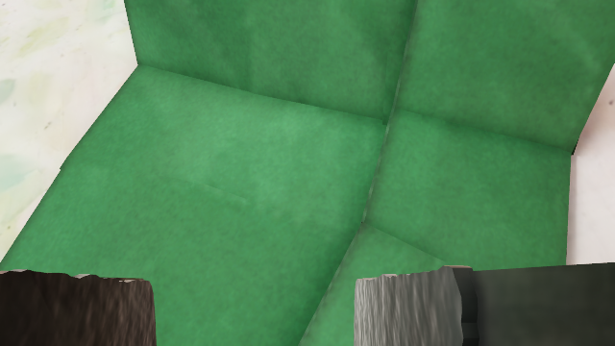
[request] Is point (320,181) more in the foreground than point (97,61)?
A) No
B) Yes
[reply] B
[request] Report the point-to-point distance between point (97,61) and point (490,185).
A) 23.0 cm
B) 48.2 cm
[reply] A
[request] Camera-to-point (140,112) range?
A) 27.1 cm
B) 235.6 cm
C) 55.7 cm
D) 114.5 cm
[reply] A
